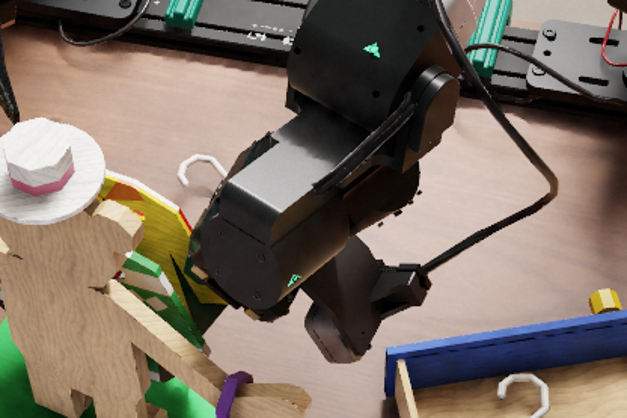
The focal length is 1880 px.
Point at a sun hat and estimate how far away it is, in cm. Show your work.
Position in the image: (38, 172)
Edge pixels: (42, 118), (42, 224)
Size in pixels = 224 - 118 = 106 px
Real size ~ 6.1 cm
Depth = focal length * real size / size in pixels = 1880 * 6.1 / 106 = 108.2 cm
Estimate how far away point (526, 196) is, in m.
1.361
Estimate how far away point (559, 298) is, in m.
1.311
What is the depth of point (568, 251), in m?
1.332
